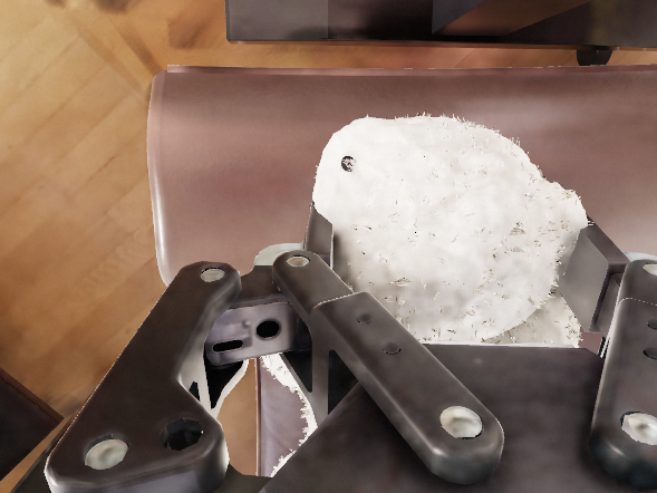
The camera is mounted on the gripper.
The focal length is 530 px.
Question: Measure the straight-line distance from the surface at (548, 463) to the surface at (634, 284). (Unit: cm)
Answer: Looks like 5.5 centimetres.

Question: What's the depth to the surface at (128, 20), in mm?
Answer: About 817 millimetres.

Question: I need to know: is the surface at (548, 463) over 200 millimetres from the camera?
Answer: No.

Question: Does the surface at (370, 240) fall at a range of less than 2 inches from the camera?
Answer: No.

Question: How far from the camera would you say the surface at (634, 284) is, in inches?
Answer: About 4.4 inches from the camera.

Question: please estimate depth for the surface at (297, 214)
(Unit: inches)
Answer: Somewhere near 9.1 inches.

